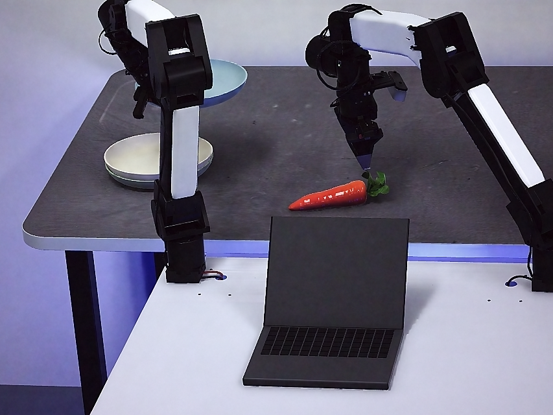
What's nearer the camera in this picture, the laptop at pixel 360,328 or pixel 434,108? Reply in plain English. Out of the laptop at pixel 360,328 and pixel 434,108, closest to the camera is the laptop at pixel 360,328.
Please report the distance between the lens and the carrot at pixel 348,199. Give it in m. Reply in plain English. The depth of the carrot at pixel 348,199 is 4.03 m.
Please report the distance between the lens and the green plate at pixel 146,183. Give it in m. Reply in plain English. Looking through the camera, the green plate at pixel 146,183 is about 4.13 m away.
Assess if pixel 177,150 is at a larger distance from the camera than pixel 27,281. nope
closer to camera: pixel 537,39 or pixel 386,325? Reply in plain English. Comparing how far pixel 537,39 and pixel 386,325 are from the camera, the nearer is pixel 386,325.
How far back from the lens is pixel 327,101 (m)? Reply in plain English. Pixel 327,101 sits 4.47 m from the camera.
